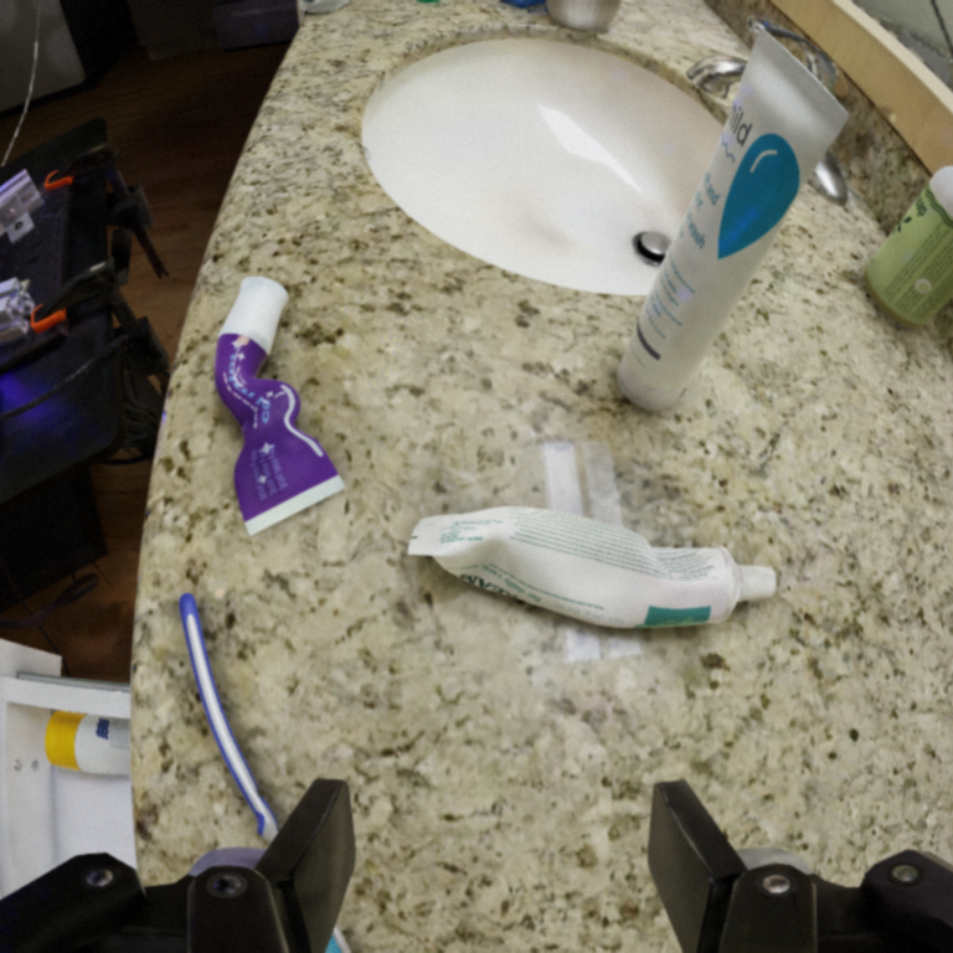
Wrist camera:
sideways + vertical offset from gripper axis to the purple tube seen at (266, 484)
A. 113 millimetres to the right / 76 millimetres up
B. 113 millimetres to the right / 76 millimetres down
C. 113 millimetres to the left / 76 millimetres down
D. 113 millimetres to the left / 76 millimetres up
D
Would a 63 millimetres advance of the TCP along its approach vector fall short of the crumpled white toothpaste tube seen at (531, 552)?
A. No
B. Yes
B
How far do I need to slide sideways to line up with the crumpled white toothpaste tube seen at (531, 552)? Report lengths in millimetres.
12 millimetres to the right
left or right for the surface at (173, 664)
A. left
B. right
A
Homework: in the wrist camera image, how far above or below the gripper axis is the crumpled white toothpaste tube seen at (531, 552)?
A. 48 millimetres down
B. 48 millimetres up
B
